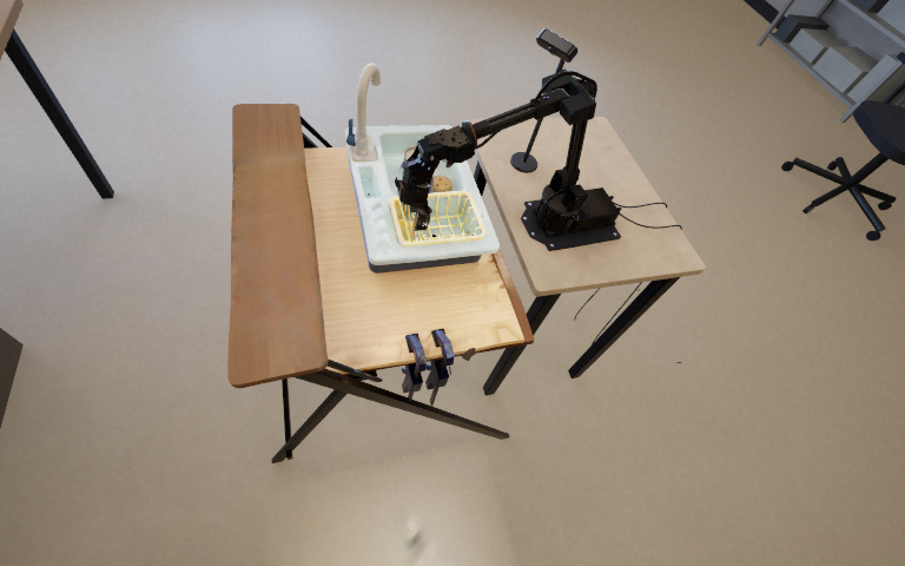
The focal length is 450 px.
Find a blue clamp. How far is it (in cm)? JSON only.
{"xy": [416, 379], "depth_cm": 86.1}
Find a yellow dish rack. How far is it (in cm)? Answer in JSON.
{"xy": [403, 224], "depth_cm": 90.5}
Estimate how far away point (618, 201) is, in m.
1.203
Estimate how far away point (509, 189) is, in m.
1.158
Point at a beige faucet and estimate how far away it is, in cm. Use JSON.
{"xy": [364, 80], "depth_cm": 85.4}
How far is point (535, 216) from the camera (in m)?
1.092
